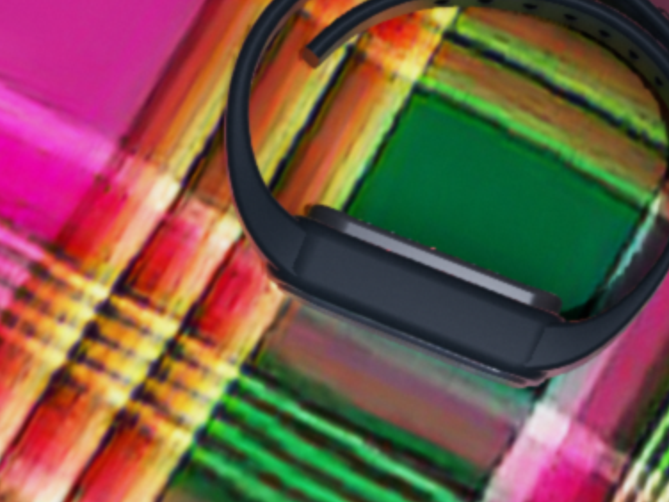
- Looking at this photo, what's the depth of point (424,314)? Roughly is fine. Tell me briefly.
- It's 31 cm away.
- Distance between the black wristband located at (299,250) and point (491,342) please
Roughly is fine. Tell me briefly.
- I get 3 cm.
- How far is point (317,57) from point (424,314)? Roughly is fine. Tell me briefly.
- My estimate is 4 cm.
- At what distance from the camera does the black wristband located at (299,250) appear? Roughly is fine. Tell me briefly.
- 31 cm.
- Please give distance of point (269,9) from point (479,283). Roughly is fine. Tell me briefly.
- ~5 cm
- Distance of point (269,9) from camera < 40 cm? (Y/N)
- Y
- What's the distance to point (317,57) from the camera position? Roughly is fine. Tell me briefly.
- About 32 cm from the camera.
